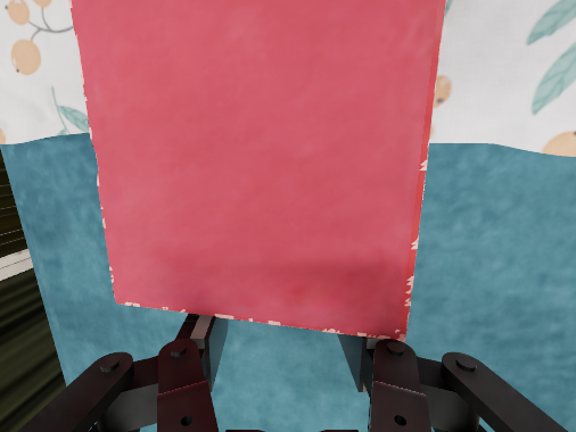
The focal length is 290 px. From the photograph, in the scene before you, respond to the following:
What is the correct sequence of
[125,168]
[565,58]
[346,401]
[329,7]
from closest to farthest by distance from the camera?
[329,7]
[125,168]
[565,58]
[346,401]

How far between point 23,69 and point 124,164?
236 millimetres

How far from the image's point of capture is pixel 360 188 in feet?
0.293

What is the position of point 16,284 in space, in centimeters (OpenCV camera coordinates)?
(-59.2, 14.9, 59.4)

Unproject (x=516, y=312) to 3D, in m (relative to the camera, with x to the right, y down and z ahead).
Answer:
(0.158, 0.067, 0.212)

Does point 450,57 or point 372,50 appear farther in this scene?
point 450,57

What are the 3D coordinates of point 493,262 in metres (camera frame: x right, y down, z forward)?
(0.139, 0.031, 0.207)

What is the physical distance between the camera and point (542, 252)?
7.87 inches

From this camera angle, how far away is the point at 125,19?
8.8 cm

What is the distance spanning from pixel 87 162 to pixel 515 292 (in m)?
0.350

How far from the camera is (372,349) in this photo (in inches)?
3.98

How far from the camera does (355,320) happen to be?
3.95 inches

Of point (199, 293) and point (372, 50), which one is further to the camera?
point (199, 293)

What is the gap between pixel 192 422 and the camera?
2.42 inches

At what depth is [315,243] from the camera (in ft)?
0.315

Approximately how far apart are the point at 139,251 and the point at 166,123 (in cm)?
5.0

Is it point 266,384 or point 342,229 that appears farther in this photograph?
point 266,384

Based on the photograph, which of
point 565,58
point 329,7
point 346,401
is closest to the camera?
point 329,7

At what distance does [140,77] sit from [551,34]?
0.708 ft

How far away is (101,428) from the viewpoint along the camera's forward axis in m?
0.081

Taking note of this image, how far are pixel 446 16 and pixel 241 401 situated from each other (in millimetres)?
344

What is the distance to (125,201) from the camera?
104 mm

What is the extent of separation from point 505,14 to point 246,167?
0.185 metres
